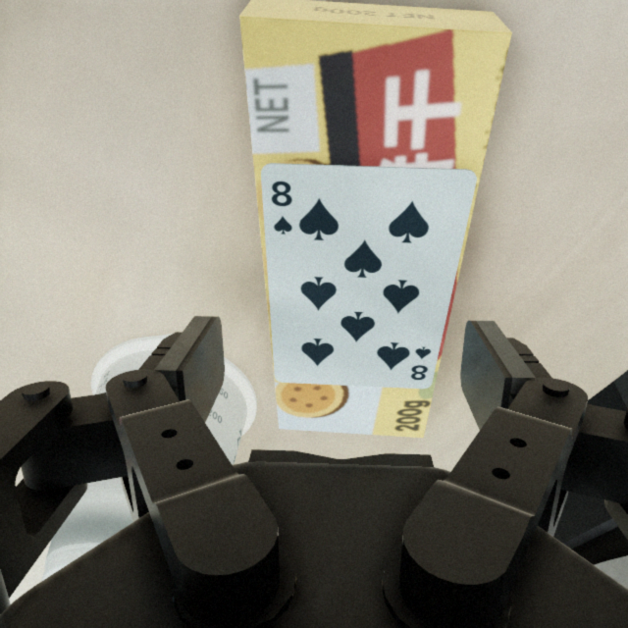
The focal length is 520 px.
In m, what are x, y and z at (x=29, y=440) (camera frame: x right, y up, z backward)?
(-0.051, -0.023, -0.094)

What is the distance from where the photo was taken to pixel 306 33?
11.9 centimetres

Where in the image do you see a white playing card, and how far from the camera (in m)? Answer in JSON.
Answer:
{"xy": [360, 282], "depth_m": 0.162}

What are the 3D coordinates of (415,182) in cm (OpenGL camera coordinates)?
(2.7, 3.5, -13.9)

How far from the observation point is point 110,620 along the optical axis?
0.060 meters

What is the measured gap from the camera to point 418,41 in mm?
119

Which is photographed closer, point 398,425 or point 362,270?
point 362,270

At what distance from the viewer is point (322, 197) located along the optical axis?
0.144 metres

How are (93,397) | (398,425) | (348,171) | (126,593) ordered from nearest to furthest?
1. (126,593)
2. (93,397)
3. (348,171)
4. (398,425)

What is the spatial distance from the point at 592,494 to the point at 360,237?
86mm

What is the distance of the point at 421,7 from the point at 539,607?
13.4cm

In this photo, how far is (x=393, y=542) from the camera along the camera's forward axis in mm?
70

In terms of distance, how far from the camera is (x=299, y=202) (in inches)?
5.71

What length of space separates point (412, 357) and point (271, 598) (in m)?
0.129

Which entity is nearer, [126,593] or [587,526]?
[126,593]

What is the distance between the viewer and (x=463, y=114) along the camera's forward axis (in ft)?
0.423

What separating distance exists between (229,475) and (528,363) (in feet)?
0.281

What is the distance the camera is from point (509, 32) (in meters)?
0.117
